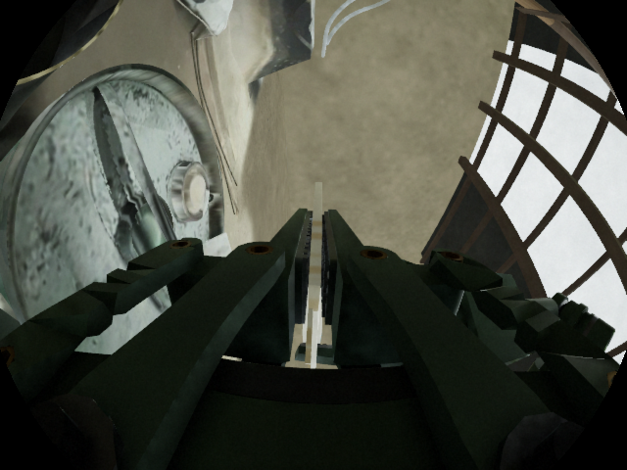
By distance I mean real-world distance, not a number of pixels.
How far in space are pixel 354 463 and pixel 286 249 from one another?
0.05 metres

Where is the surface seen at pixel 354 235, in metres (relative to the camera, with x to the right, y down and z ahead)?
(0.014, 0.000, 0.077)

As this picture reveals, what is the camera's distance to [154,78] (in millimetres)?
124

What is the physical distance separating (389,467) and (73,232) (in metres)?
0.17

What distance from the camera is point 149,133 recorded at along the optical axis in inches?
5.91

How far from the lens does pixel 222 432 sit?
0.01 metres

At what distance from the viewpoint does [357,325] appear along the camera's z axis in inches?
1.84

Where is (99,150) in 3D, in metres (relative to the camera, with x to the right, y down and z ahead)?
(-0.144, -0.057, 0.099)

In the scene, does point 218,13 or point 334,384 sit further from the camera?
point 218,13

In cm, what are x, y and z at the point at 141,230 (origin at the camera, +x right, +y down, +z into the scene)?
(-14.8, -0.4, 15.9)

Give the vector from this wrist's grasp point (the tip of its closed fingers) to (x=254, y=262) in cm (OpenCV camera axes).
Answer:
(-1.3, 0.7, -8.2)

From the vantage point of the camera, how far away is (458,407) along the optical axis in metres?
0.01

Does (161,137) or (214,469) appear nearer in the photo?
(214,469)

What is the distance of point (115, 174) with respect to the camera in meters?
0.12

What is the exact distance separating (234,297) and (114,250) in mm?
166

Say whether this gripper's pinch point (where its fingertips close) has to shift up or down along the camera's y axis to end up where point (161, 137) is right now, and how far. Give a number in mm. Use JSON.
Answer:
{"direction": "up", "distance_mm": 89}

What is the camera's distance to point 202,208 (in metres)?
0.24

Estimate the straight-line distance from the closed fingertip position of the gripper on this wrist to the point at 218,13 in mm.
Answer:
897

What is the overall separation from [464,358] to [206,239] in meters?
0.31

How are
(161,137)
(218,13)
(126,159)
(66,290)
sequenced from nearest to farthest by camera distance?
(66,290), (126,159), (161,137), (218,13)

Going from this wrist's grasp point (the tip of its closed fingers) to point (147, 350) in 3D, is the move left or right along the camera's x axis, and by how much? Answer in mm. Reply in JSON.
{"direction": "left", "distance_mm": 19}

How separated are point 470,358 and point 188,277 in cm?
5.1

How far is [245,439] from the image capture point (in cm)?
1.4

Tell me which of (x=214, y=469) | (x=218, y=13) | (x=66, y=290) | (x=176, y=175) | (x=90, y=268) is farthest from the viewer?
(x=218, y=13)

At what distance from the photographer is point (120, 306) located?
0.03 meters

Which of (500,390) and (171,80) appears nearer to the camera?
(500,390)
